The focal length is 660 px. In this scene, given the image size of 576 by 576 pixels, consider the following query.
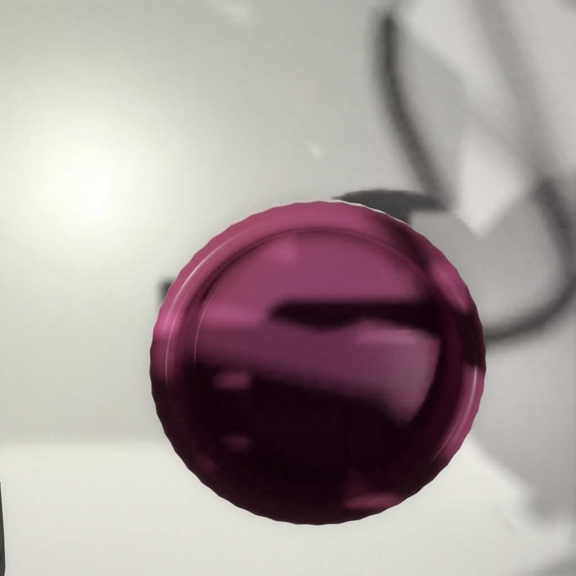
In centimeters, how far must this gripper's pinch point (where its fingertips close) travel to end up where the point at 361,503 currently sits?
1.7

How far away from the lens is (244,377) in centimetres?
10.6

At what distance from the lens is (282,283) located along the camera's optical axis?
104mm

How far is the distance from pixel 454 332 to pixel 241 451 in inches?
1.55

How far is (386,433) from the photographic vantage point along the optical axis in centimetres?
10.8

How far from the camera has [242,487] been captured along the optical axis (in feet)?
0.34

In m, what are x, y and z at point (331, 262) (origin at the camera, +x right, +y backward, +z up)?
(0.007, -0.103, 0.004)

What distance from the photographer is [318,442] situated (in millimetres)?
108

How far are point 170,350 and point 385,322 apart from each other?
34 mm

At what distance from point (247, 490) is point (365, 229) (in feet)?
0.14

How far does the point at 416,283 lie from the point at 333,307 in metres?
0.01

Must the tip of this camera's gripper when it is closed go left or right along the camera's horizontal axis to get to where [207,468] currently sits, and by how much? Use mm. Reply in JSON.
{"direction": "left", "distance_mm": 20}

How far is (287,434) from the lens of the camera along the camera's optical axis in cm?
10.8

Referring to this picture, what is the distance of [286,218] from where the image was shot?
3.72 inches

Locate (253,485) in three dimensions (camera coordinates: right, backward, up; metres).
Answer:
(-0.005, -0.104, -0.031)

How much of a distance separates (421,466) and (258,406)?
27mm

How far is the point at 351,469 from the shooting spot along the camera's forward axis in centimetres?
10.9

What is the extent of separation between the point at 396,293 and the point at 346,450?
27 millimetres

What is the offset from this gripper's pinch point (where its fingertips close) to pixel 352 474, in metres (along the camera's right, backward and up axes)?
(0.003, -0.020, -0.008)

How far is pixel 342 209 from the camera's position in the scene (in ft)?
0.31

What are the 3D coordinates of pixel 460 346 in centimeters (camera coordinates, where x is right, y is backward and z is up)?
(2.6, -9.9, -0.9)
